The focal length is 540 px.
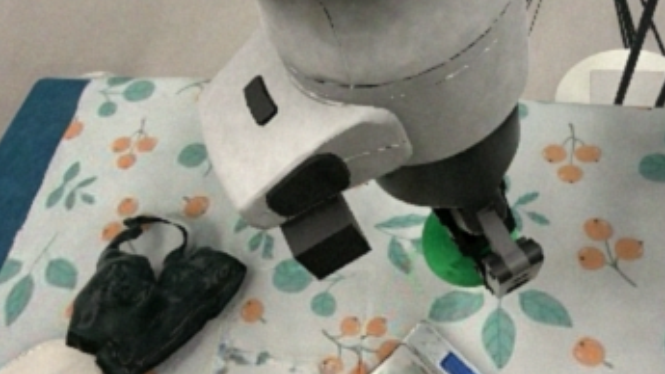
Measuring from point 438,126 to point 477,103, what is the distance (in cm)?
1.5

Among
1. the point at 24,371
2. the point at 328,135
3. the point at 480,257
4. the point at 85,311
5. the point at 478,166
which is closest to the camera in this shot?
the point at 328,135

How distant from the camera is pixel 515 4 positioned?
16.5 centimetres

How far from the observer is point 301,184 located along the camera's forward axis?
193 mm

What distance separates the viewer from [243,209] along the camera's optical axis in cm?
19.3

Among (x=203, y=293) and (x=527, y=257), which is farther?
(x=203, y=293)

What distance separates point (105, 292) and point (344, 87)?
346 millimetres

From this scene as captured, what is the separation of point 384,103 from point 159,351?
0.345 m

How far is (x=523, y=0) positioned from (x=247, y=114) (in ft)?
0.335

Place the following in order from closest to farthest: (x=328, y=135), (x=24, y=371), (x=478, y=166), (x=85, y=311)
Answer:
(x=328, y=135) → (x=478, y=166) → (x=85, y=311) → (x=24, y=371)

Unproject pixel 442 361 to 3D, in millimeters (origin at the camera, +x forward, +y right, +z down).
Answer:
(386, 83, 130)

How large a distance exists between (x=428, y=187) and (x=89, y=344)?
0.338 m

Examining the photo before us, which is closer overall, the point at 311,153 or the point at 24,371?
the point at 311,153

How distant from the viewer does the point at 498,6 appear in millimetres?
157

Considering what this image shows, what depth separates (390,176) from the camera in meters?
0.227

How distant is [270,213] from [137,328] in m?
0.303

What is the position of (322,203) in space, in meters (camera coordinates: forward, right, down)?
(0.208, -0.003, 0.007)

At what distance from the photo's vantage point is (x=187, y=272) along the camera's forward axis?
471mm

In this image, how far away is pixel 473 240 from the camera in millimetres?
286

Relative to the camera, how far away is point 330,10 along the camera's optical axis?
0.484ft

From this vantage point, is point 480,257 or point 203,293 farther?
point 203,293

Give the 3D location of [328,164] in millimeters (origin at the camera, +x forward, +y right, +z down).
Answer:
(187, 0, -7)

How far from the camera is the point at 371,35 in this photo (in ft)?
0.497
